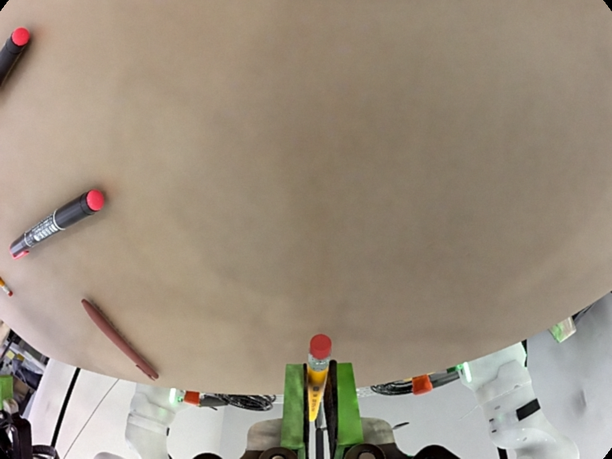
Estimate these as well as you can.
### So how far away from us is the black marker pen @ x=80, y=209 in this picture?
0.077 metres.

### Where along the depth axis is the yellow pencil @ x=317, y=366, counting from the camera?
0.079 metres.

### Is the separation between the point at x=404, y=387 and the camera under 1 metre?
Yes.

